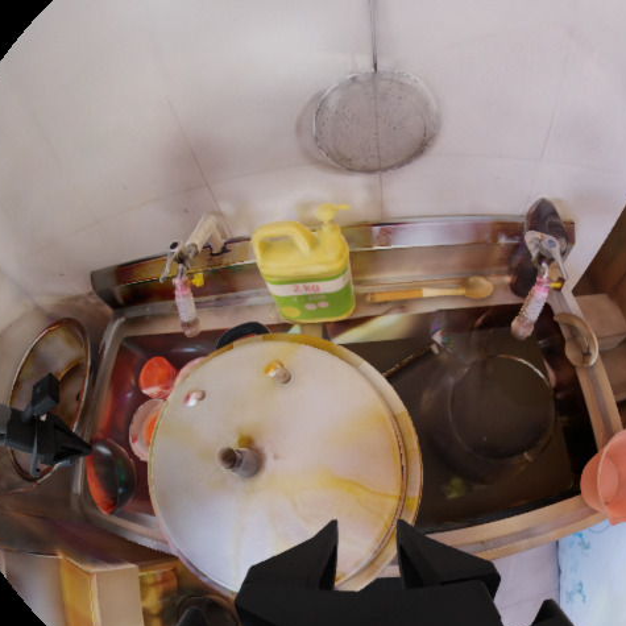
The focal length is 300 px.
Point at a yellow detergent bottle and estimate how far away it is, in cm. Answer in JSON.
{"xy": [322, 285], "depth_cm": 49.7}
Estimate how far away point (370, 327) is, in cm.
63.8
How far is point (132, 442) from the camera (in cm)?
57.4
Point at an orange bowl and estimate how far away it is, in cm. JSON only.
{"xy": [161, 370], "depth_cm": 71.2}
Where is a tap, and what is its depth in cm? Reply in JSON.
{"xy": [187, 310], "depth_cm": 45.4}
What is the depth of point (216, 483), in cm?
23.4
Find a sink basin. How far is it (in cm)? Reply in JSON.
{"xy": [571, 388], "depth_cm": 50.8}
